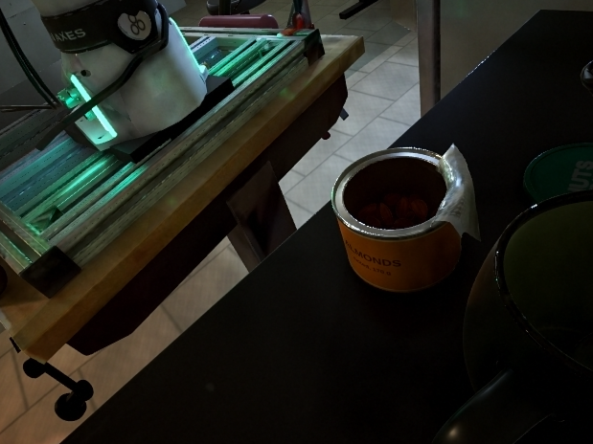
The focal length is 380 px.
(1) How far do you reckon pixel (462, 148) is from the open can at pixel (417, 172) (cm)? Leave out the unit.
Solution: 9.5
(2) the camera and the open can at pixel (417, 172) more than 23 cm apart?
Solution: yep
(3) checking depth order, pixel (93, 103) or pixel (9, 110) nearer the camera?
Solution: pixel (93, 103)
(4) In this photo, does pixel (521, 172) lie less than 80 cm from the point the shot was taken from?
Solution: yep
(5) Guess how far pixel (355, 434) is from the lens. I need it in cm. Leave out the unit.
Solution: 21.5
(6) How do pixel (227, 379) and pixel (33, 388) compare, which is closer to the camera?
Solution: pixel (227, 379)
